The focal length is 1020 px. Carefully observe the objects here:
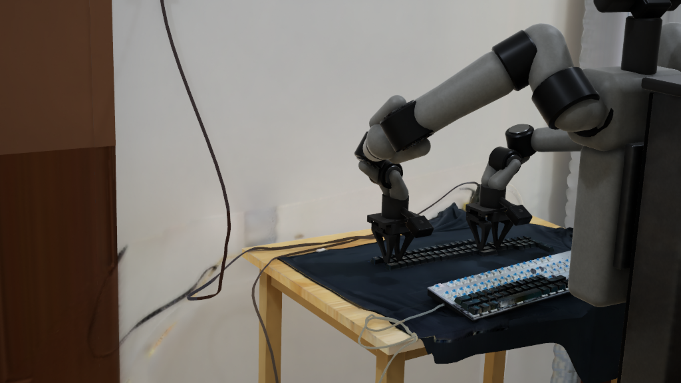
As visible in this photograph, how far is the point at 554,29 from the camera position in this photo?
1703mm

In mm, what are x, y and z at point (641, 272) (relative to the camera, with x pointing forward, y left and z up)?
(1719, -509, -137)

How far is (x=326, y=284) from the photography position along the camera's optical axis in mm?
2068

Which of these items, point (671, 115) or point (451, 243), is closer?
point (671, 115)

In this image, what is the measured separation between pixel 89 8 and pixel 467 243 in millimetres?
978

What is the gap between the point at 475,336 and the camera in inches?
74.23

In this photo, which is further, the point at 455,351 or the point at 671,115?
the point at 455,351

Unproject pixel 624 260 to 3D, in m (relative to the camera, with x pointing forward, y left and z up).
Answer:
(1.751, -0.490, -0.119)

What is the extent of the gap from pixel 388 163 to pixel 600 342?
56.7 centimetres

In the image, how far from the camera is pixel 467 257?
225.9cm

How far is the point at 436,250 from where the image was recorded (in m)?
2.282

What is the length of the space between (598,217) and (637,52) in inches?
11.35

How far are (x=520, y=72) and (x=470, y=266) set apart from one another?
0.623 metres

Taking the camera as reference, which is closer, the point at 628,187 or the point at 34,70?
the point at 628,187

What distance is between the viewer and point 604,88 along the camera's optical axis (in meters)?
1.688

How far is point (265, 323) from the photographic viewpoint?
229.5 cm

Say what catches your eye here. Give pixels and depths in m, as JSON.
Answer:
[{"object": "dark brown cord", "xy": [191, 100], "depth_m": 2.056}, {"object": "grey keyboard cable", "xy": [392, 320], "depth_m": 1.882}]

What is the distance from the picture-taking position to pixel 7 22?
1954 millimetres
